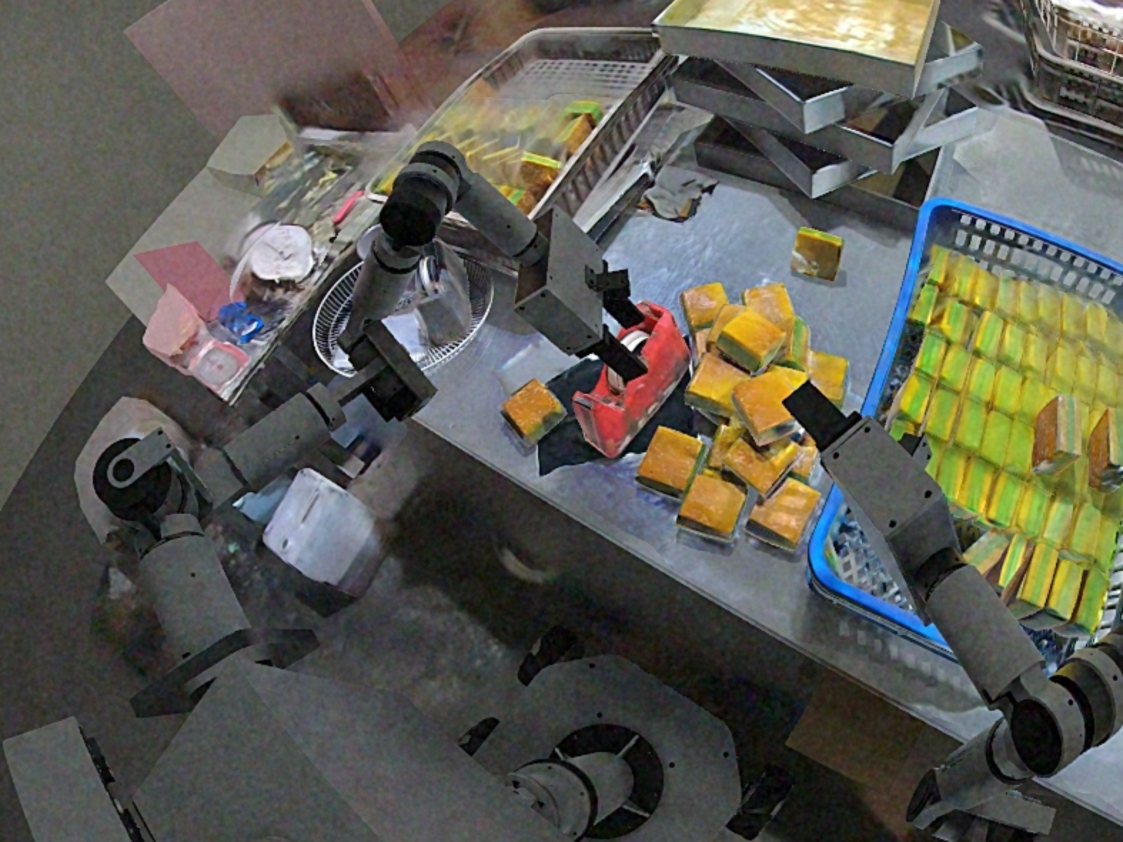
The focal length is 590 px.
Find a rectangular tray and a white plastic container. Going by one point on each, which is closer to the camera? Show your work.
Rectangular tray: at (862, 10), depth ~ 76.9 cm
White plastic container: at (336, 527), depth ~ 165.3 cm
Depths: 76.9 < 165.3
Closer: rectangular tray
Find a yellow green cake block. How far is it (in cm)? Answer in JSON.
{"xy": [1018, 548], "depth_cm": 47.3}
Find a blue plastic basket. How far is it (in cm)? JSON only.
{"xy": [938, 234], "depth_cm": 68.0}
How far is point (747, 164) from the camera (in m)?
0.972
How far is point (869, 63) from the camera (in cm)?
63.7
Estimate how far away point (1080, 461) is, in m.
0.468
